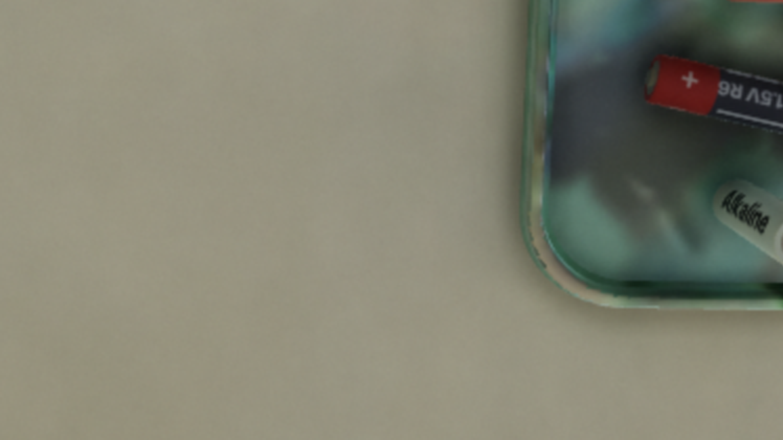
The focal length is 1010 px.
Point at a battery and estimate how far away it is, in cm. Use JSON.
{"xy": [763, 208], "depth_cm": 25.1}
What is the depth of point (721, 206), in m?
0.277
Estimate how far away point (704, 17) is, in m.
0.275
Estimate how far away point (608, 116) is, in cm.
28.0
